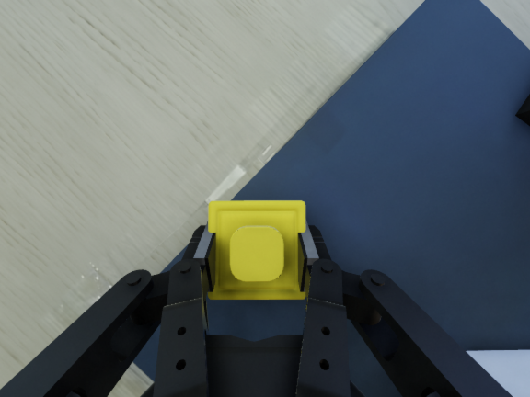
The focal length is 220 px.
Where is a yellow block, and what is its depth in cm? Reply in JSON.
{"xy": [256, 263], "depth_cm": 10.6}
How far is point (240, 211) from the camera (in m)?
0.12
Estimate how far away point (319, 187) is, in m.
0.18
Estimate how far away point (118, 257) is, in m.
0.17
